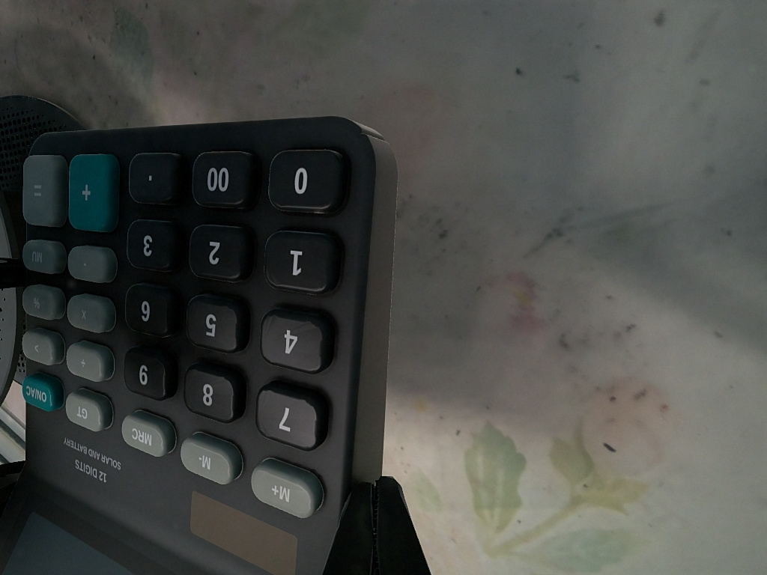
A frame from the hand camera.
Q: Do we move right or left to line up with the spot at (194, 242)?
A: Left
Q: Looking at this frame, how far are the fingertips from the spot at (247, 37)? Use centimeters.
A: 21.6 centimeters
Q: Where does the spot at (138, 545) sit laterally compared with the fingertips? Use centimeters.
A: 6.3 centimeters to the left
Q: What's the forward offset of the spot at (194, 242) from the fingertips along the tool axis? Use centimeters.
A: 3.1 centimeters
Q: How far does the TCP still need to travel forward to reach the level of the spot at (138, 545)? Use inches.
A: 0.3 inches
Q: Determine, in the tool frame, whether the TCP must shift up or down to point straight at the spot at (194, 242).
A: Up
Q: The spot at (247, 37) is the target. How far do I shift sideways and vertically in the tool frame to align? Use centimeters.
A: 6.1 centimeters to the left, then 9.4 centimeters up
